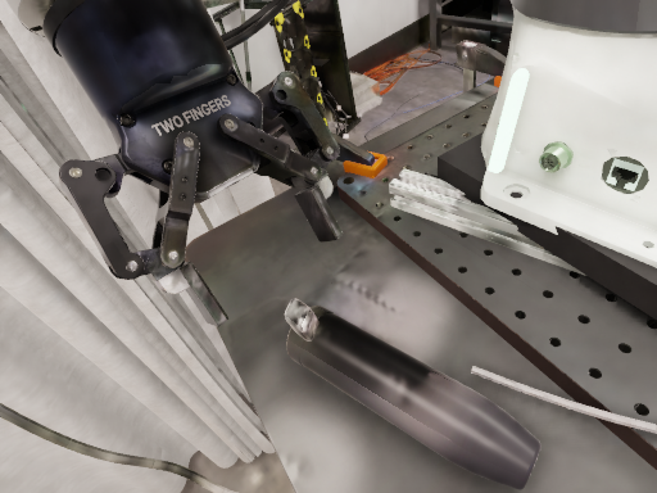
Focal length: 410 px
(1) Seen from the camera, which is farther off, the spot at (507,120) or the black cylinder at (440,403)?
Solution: The spot at (507,120)
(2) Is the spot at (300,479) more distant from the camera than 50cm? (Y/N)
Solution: N
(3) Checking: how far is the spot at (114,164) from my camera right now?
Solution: About 19.7cm
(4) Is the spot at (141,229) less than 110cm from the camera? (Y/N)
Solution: Y
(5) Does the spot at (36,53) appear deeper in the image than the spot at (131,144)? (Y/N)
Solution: Y
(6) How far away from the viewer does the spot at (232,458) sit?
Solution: About 96.6cm
